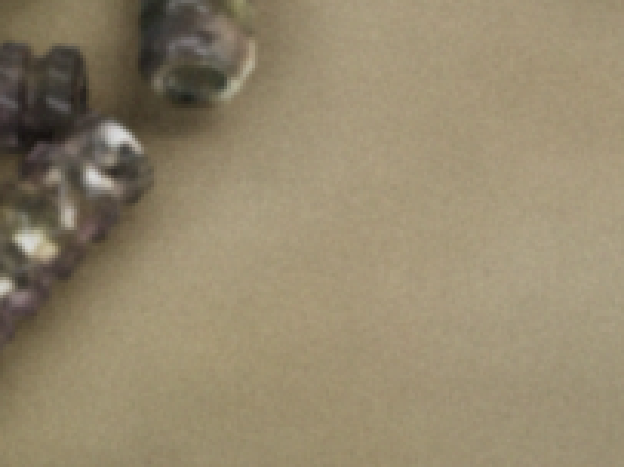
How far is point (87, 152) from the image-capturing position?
0.479 ft

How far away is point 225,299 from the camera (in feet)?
0.49

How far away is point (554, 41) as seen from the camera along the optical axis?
0.557 ft

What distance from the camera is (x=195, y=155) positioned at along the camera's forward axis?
15.8cm

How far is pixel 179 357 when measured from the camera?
14.6cm

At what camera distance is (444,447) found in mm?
144

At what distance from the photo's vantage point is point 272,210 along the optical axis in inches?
6.12

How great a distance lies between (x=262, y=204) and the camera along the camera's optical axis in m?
0.16

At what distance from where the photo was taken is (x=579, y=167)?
161mm

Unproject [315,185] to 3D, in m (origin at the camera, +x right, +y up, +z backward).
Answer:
(0.000, 0.005, -0.157)
